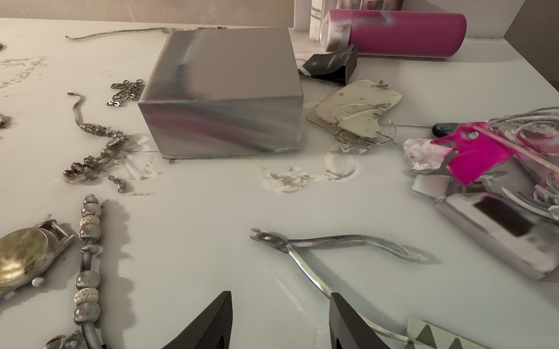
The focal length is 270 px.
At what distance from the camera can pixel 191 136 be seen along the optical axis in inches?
8.48

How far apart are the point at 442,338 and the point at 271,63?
0.713 ft

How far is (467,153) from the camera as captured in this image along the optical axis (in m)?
0.194

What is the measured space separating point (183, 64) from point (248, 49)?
5.7cm

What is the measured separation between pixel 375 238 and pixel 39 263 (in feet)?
0.679

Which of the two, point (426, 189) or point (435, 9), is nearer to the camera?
point (426, 189)

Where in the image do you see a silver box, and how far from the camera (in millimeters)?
(205,92), 198 millimeters

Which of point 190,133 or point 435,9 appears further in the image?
point 435,9

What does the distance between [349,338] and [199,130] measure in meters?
0.179

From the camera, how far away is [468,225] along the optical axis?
0.182 metres

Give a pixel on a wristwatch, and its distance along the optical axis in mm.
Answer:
[18,252], 166 mm

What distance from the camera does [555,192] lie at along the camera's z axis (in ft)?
0.637

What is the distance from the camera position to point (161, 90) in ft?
0.655

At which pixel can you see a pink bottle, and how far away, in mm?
(418, 28), 310 mm

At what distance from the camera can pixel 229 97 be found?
193mm

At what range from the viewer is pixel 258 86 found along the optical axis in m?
0.202

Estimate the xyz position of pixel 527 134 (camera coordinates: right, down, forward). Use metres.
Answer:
(0.216, -0.035, 0.236)

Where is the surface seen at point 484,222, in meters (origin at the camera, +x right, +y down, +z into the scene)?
(0.137, 0.032, 0.181)

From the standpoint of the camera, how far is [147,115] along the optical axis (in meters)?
0.198

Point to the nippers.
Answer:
(275,243)

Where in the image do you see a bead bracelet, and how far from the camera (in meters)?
(75, 168), 0.214 meters

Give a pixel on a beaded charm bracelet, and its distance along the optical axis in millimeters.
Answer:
(85, 296), 150 millimeters

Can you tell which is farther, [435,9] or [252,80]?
[435,9]
